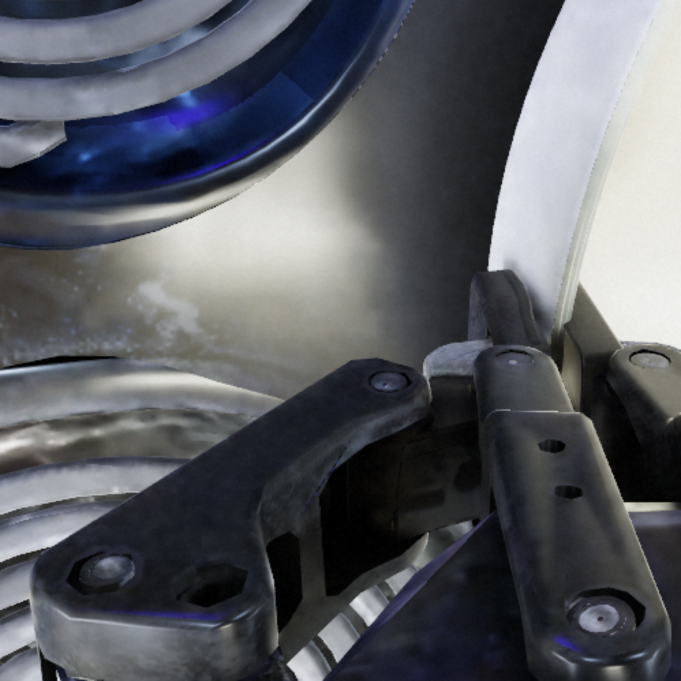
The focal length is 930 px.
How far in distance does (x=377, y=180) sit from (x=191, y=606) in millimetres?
140

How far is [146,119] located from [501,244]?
8.7cm

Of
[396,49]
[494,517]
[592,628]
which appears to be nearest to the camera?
[592,628]

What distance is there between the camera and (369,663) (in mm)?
83

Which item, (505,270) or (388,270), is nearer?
(505,270)

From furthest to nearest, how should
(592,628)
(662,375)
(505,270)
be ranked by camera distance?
(505,270) > (662,375) > (592,628)

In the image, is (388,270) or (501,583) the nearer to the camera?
(501,583)

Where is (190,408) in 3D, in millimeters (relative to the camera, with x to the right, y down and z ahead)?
(-35, 16, 223)

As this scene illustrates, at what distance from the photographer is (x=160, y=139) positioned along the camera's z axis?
0.207 m

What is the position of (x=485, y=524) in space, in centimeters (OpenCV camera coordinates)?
(1.6, 2.0, 10.0)

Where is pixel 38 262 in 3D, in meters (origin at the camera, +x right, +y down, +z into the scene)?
(-0.063, -0.017, 0.199)

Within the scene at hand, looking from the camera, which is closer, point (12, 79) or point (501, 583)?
point (501, 583)

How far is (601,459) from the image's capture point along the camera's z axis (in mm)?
98

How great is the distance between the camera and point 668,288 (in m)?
0.222

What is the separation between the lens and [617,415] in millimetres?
130

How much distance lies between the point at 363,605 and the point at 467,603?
16.8 centimetres

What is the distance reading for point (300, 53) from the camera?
0.207m

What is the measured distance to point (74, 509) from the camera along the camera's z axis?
0.220 metres

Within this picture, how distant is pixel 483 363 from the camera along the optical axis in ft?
0.422

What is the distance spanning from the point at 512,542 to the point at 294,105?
13.9 cm

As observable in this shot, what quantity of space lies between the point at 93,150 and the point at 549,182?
10.3cm

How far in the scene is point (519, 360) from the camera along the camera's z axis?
0.428 ft

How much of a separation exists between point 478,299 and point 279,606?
0.228ft
